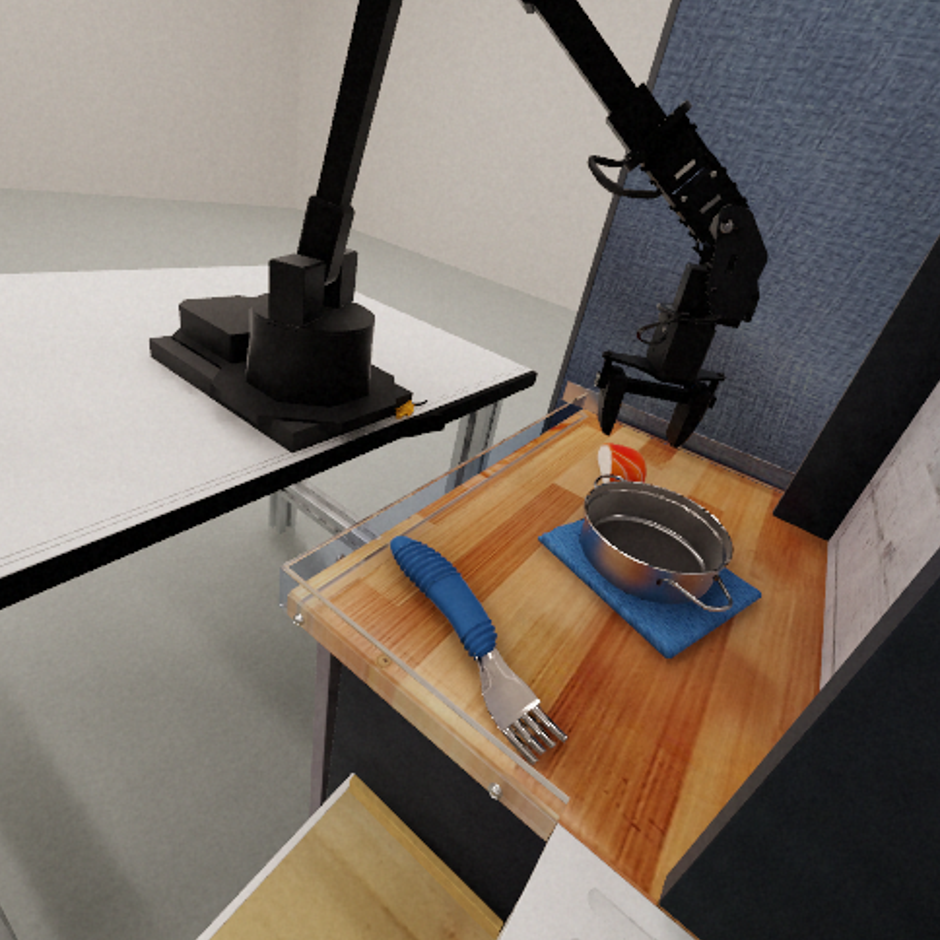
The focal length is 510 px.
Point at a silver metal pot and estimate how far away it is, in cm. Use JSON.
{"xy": [637, 550], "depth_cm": 36.4}
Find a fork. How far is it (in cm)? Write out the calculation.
Pixel: (449, 587)
Opposite edges: (405, 536), (545, 751)
Span in the image = √((545 − 405)² + (751 − 536)²) = 257 px
Actual span ≈ 13.7 cm
Depth = focal length × actual span ÷ span in the image = 510 × 13.7 ÷ 257 = 27.2 cm
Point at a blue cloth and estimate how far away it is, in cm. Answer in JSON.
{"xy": [684, 620], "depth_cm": 31.2}
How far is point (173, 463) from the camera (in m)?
0.36
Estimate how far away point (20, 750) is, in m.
0.65
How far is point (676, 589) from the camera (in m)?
0.31
